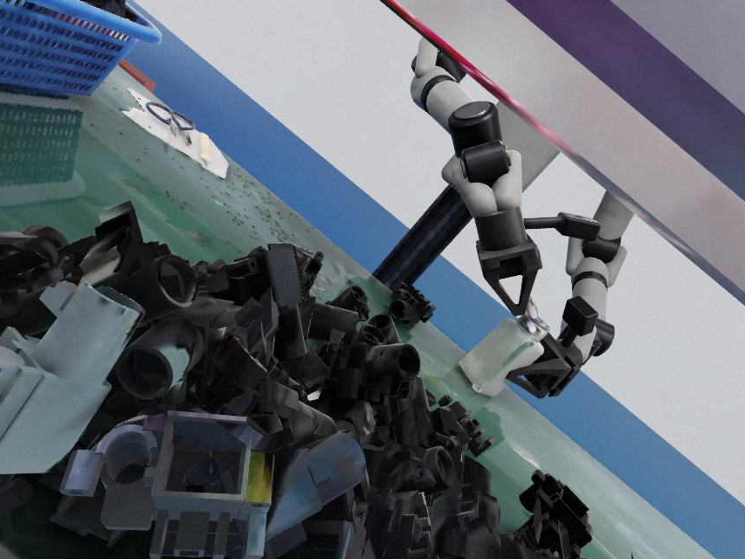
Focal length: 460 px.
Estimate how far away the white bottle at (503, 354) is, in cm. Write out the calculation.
Real size ≈ 10.5 cm
Opposite edges: (470, 385), (525, 334)
Size in the image = √((525 - 470)² + (385 - 334)²) = 75 px
Depth = focal length · real size / size in the image = 460 · 10.5 / 75 = 64.4 cm
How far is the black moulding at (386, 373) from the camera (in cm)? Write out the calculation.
Real size ≈ 6.8 cm
Opposite edges: (328, 375), (419, 373)
Size in the image = √((419 - 328)² + (375 - 373)²) = 91 px
Depth = focal length · real size / size in the image = 460 · 6.8 / 91 = 34.4 cm
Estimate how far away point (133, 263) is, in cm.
20.7
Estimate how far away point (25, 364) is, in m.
0.167
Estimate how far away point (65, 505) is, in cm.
19.5
